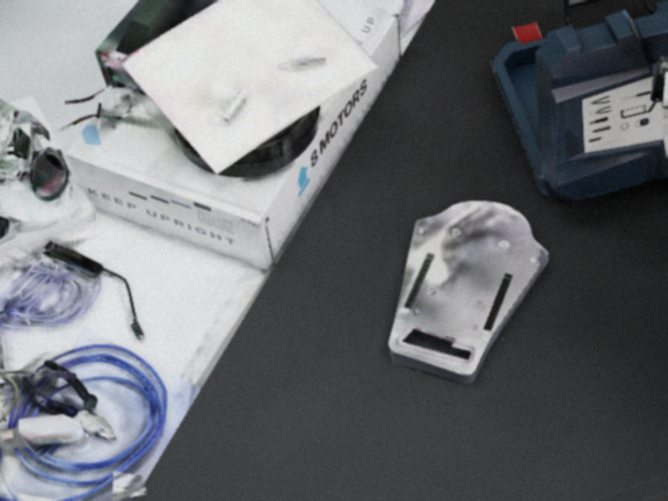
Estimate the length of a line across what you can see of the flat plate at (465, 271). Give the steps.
Physical span: about 16.1 cm
Opposite edges: (405, 271), (519, 304)
Span in pixels = sqrt((519 - 405)^2 + (304 - 271)^2) = 119 px
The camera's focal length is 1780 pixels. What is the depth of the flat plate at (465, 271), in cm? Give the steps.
Depth = focal length * physical span / span in pixels = 1780 * 16.1 / 119 = 240.8 cm
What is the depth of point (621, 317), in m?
2.364
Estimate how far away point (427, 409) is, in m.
2.324
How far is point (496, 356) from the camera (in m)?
2.356
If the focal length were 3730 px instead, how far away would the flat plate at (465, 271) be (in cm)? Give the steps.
Depth = focal length * physical span / span in pixels = 3730 * 16.1 / 119 = 504.6 cm
